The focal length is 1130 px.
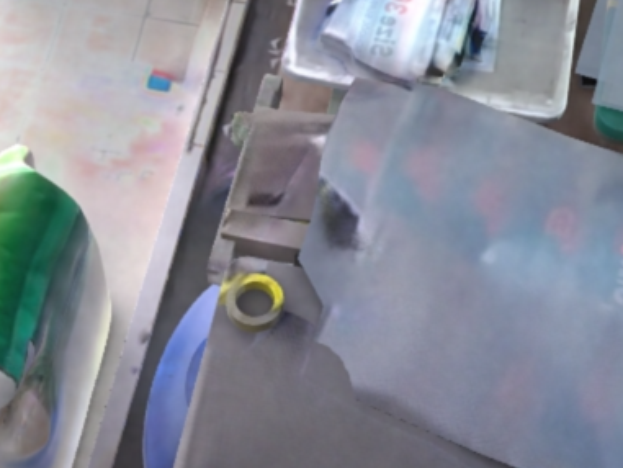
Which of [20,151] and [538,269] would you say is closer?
[538,269]

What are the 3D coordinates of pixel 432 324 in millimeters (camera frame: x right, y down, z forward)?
(150, 113, 1412)

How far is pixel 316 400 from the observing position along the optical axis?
1393 millimetres

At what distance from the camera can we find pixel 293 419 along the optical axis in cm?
138.0

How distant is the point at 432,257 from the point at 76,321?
81.3 cm

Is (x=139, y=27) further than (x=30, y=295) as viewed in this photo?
Yes

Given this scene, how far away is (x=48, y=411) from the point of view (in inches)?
73.98

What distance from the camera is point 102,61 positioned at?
2.702 meters

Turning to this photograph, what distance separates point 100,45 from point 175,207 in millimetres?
558

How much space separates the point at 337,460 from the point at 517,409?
0.227 m

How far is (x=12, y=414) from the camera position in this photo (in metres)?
1.845

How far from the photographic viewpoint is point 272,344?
1.426 m

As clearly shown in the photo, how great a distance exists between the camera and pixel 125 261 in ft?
8.045

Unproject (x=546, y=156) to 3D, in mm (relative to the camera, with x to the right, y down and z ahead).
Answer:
(318, -104, 1559)

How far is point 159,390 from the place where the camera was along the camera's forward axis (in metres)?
1.840

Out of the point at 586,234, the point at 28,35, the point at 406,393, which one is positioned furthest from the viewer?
the point at 28,35

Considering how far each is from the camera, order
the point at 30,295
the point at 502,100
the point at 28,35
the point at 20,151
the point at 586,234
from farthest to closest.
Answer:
the point at 28,35 → the point at 20,151 → the point at 30,295 → the point at 502,100 → the point at 586,234

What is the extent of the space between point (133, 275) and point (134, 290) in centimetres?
3.6

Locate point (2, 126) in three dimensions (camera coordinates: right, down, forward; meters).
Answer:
(-0.719, -0.250, 2.606)

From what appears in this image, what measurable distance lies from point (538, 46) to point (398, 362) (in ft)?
1.794

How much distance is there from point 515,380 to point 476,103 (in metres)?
0.401

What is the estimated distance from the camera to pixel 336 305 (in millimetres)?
1439

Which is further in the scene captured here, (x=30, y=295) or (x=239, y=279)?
(x=30, y=295)
